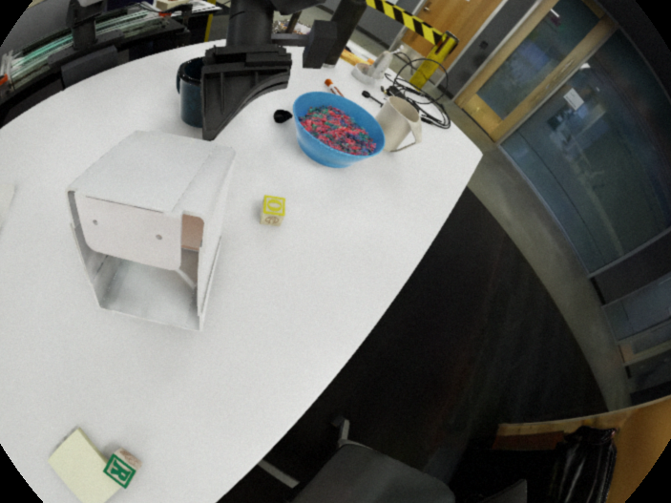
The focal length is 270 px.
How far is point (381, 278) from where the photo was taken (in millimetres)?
400

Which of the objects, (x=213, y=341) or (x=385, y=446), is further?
(x=385, y=446)

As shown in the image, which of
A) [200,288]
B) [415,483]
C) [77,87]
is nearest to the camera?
[200,288]

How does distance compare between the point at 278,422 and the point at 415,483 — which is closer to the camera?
the point at 278,422

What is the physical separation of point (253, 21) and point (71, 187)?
0.253 m

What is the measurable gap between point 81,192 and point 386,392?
1.283m

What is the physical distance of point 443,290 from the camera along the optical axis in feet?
5.036

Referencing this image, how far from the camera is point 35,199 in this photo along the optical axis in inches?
8.17

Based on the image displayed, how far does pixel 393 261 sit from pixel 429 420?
1.170m

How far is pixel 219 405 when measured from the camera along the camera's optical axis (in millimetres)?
239

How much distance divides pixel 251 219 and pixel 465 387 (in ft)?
5.043

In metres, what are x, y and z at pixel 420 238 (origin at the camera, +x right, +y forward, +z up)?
(0.156, 0.476, 0.024)

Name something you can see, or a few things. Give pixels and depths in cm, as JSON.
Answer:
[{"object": "small yellow-framed cube", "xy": [276, 218], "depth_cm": 34.4}, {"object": "white box", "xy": [136, 255], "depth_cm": 15.3}, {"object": "green letter block", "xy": [127, 463], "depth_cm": 14.5}]

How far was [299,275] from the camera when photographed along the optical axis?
34.8 centimetres

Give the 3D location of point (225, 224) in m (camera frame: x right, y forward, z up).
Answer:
(-0.146, 0.333, 0.035)

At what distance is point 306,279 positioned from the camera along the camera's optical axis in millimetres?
350

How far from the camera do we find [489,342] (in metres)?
1.527

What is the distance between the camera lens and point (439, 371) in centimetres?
127.8
